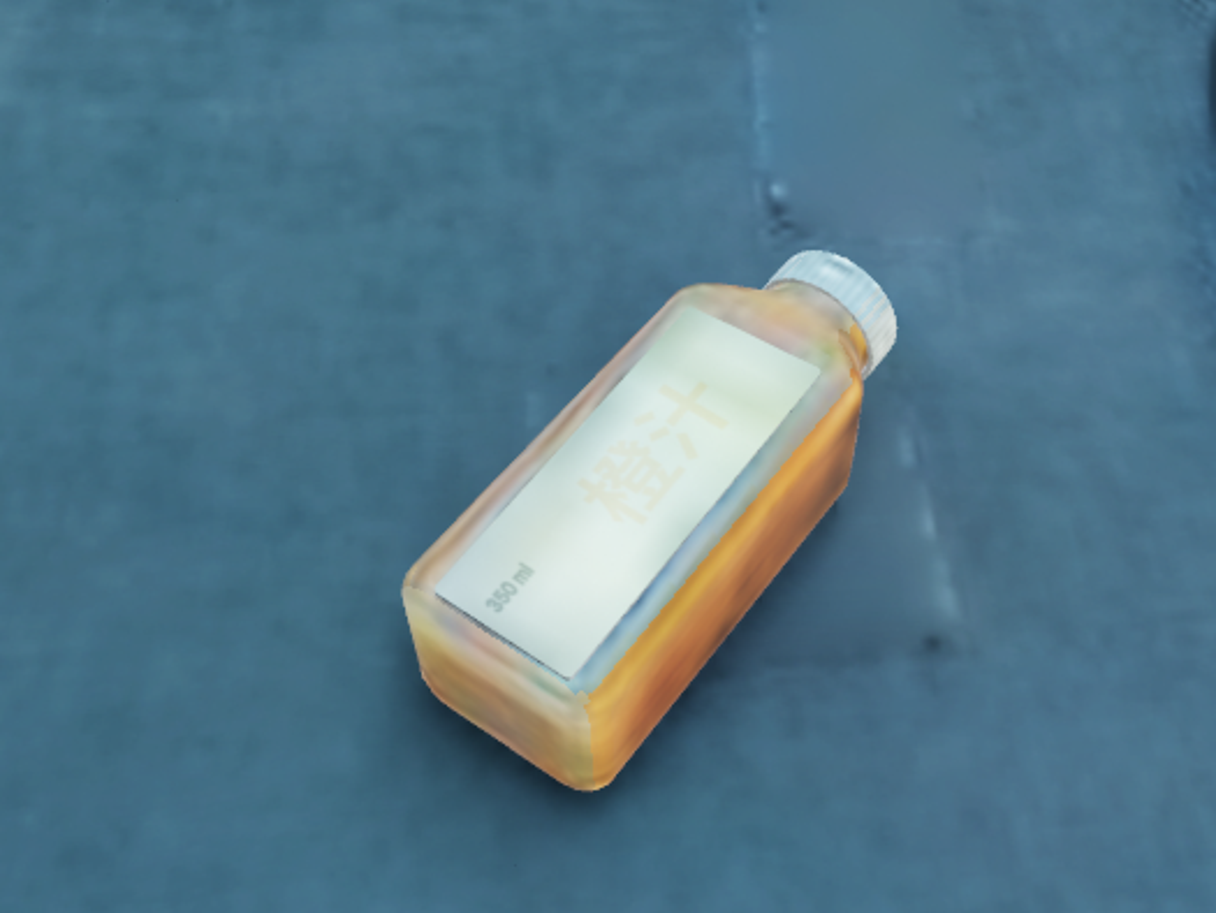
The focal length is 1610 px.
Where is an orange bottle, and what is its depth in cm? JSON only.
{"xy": [737, 429], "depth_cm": 40.0}
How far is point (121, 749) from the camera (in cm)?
40.9
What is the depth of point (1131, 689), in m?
0.43
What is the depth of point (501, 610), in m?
0.37
